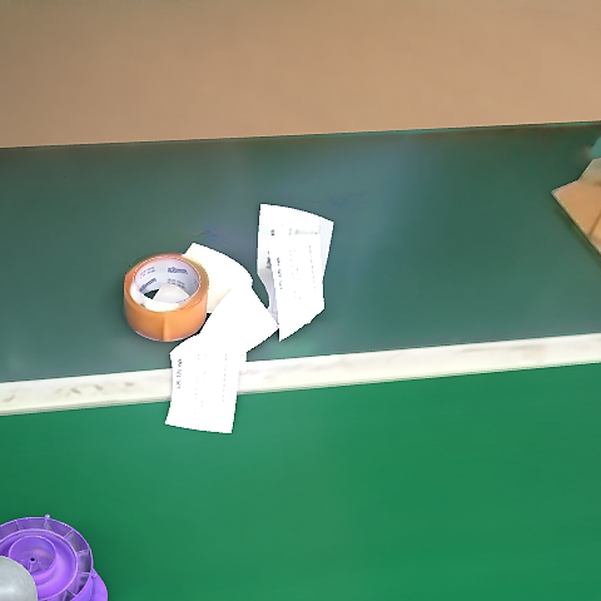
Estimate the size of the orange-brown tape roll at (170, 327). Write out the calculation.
Real size ≈ 11.5 cm
Edge pixels: (164, 341), (167, 251)
Size in the image = √((167 − 164)² + (341 − 251)²) = 90 px
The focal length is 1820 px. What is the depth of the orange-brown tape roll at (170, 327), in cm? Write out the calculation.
Distance = focal length × real size ÷ size in the image = 1820 × 11.5 ÷ 90 = 232.6 cm
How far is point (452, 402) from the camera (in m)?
2.26
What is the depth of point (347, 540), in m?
2.09
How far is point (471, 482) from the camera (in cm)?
217.4
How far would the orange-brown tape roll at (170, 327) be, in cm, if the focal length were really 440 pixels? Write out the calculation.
Distance = focal length × real size ÷ size in the image = 440 × 11.5 ÷ 90 = 56.2 cm
